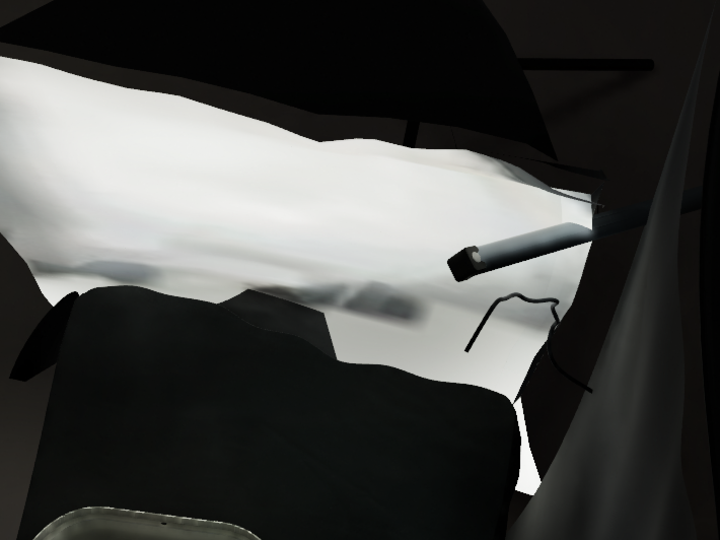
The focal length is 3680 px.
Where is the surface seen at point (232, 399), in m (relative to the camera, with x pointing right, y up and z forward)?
(-0.142, -0.144, 4.099)

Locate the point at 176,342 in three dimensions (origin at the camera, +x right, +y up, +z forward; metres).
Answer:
(-0.205, -0.081, 4.119)

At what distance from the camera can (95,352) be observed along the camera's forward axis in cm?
412.2

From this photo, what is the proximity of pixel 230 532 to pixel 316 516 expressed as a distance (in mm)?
107

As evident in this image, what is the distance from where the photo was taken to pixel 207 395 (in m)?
4.102

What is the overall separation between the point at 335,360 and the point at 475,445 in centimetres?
18.3

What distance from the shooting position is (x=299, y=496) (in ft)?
13.344

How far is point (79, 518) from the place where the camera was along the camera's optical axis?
402.4cm

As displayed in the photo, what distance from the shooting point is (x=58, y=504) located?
4.081 m

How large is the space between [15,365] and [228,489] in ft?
1.043

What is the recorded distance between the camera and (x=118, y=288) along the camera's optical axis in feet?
13.578

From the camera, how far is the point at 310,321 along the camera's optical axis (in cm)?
417.9

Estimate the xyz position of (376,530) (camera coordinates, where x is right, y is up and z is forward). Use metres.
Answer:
(0.018, -0.286, 4.053)

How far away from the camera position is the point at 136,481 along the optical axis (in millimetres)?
4082

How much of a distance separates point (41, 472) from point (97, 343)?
15.8cm

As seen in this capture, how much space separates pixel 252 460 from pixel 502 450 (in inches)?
10.93

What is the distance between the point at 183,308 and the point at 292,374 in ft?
0.478

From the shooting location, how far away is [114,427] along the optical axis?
4.099 meters
